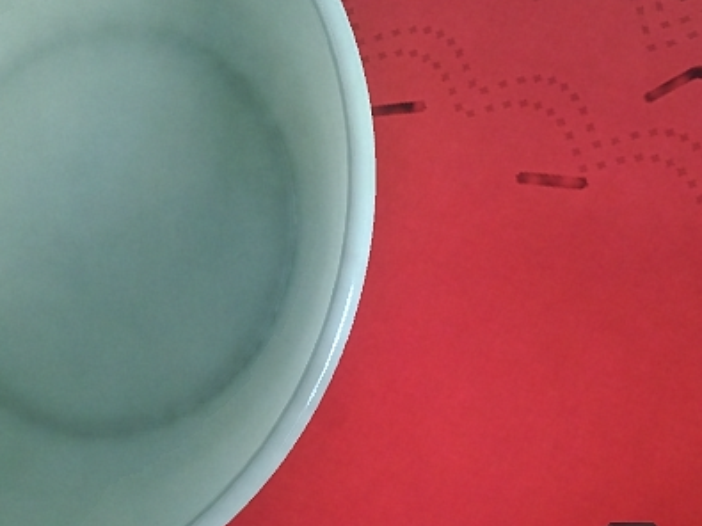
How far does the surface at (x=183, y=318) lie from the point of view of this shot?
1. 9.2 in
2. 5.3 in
1
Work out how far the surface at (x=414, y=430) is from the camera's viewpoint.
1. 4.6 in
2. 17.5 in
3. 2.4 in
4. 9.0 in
4
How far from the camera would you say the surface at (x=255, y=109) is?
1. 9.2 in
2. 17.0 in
1
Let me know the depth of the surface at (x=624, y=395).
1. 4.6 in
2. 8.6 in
2
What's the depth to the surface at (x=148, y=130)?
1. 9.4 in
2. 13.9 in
1
